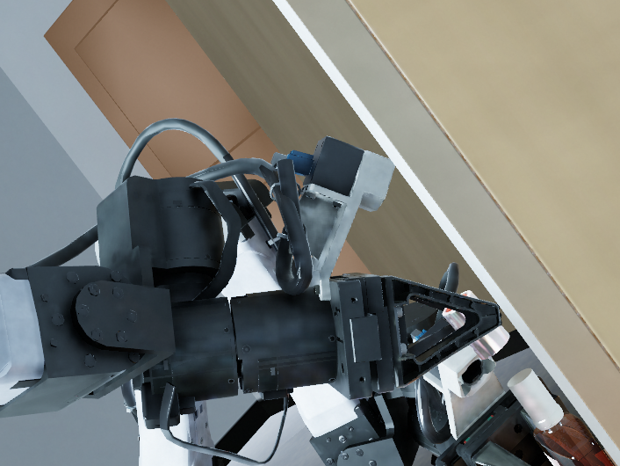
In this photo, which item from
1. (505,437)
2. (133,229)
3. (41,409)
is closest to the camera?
(41,409)

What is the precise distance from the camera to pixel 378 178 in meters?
0.549

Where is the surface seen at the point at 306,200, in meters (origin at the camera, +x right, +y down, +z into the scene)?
(-0.002, -0.019, 0.555)

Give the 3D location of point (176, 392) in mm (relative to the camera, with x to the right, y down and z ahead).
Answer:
(-73, 87, 524)

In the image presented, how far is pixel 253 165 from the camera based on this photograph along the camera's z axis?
1.927 ft

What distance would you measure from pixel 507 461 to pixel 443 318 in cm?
10.5

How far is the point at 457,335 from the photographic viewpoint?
0.554 meters

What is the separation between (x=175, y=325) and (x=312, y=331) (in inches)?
2.97

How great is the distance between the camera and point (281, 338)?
52.6cm

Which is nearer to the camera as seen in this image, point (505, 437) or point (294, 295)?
point (294, 295)

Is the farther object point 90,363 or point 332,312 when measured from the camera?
point 332,312

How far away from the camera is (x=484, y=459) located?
65.3cm

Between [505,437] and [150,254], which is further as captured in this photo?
[505,437]

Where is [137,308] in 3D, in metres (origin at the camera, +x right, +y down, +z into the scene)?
(-0.088, 0.038, 0.486)

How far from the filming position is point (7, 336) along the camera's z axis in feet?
1.442

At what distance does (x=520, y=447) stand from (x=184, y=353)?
0.290 meters

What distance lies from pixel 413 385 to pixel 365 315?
23.7 centimetres

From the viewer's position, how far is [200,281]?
54.8 centimetres

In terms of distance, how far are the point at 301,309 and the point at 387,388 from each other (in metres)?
0.065

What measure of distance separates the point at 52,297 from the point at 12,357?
0.038 meters

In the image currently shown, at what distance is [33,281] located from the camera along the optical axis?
46.1 cm

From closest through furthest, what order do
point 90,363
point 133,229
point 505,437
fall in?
point 90,363 < point 133,229 < point 505,437

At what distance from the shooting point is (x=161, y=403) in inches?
20.47
